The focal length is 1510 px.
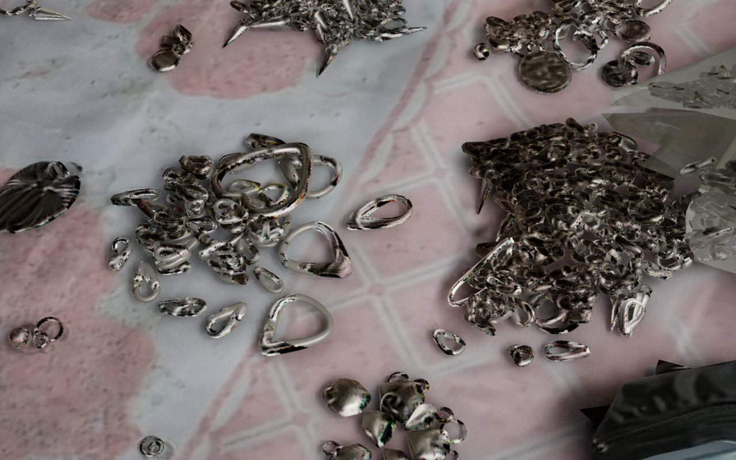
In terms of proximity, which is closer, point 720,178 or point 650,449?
point 650,449

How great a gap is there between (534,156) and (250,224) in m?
0.09

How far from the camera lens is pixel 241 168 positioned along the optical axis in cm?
48.8

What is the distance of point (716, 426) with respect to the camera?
403 mm

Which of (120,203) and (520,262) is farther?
(120,203)

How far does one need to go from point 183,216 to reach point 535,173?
11.0cm

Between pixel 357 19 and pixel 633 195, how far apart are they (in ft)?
0.40

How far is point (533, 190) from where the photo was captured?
18.65 inches

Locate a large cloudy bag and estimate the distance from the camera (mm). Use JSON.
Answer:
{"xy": [672, 91], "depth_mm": 469}

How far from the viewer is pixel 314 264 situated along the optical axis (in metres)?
0.46

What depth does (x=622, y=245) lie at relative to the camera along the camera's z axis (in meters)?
0.45

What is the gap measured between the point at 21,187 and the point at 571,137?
17.7cm

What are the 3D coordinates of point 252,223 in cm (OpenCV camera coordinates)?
(-3.6, -0.2, 46.4)

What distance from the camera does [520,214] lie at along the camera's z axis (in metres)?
0.46

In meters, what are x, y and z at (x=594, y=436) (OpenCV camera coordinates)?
(0.061, 0.055, 0.404)

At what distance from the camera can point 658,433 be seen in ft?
1.32

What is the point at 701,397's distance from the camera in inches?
16.13

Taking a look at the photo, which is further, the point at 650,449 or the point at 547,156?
the point at 547,156

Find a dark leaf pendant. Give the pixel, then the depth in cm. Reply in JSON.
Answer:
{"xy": [38, 206], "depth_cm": 48.2}
